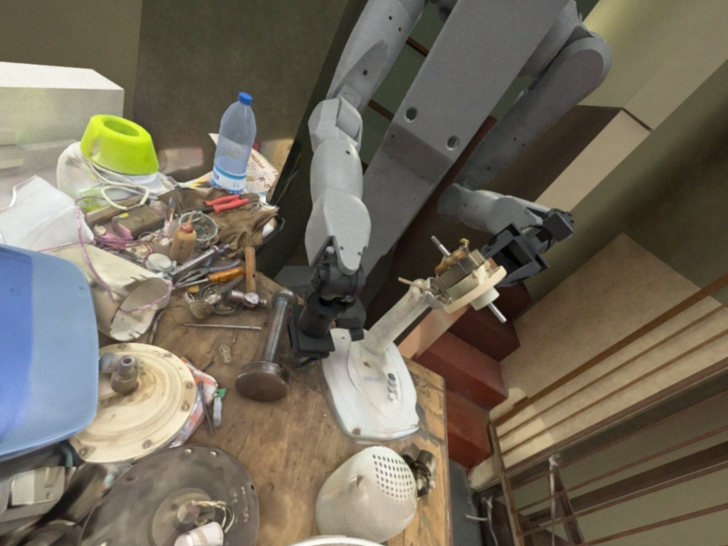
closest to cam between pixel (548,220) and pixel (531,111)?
pixel (548,220)
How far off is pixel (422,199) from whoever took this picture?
91.2 centimetres
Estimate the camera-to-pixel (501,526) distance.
135.6 centimetres
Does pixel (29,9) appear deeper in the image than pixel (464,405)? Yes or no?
no
